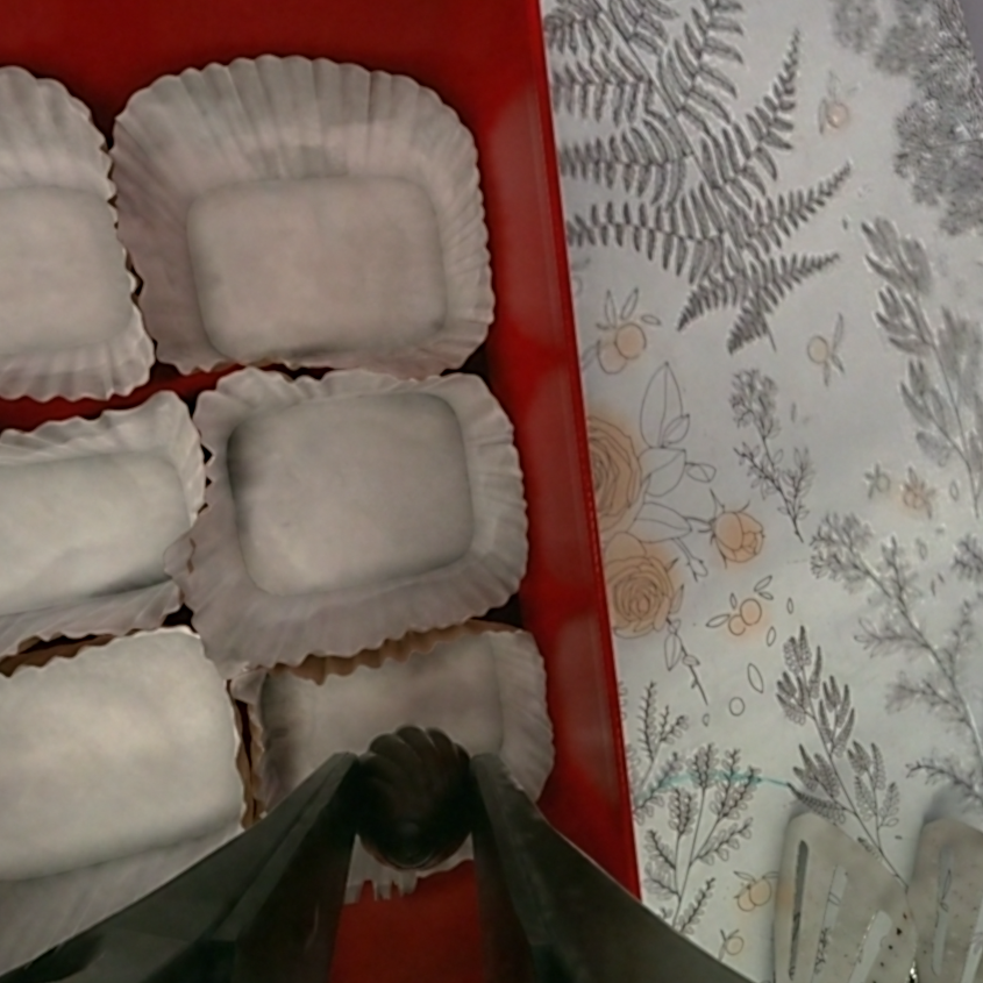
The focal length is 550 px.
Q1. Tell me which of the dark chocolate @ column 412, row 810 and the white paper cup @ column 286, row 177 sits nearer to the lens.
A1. I'd say the dark chocolate.

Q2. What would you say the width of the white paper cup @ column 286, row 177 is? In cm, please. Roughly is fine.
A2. About 9 cm.

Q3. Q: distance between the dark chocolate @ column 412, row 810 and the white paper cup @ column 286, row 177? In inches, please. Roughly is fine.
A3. I get 6 in.

